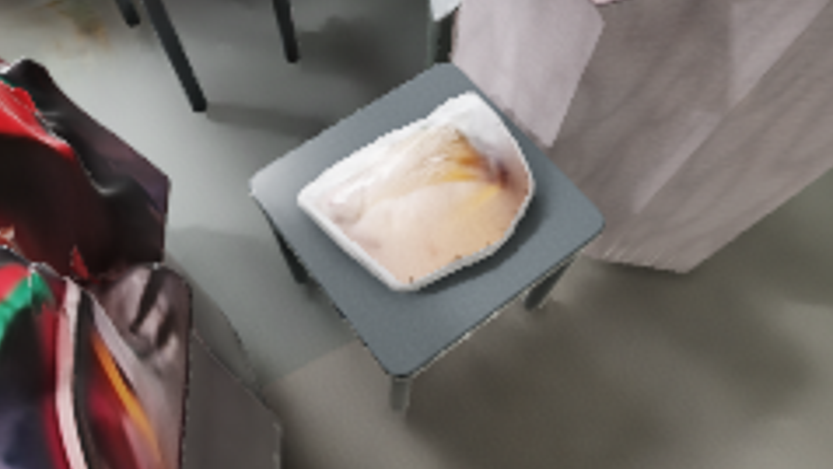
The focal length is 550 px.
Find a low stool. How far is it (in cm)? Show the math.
Position in the image: (565, 232)
Endpoints: (325, 295), (527, 140)
Size in the image = √((527 − 325)² + (295 − 140)²) = 255 px
Actual size ≈ 29.5 cm
Distance = focal length × actual size / size in the image = 550 × 29.5 / 255 = 63.6 cm
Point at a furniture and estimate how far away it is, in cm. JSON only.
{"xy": [169, 36], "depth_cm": 82.1}
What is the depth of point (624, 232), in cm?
80.2
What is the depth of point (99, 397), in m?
0.29
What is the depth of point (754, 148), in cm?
60.4
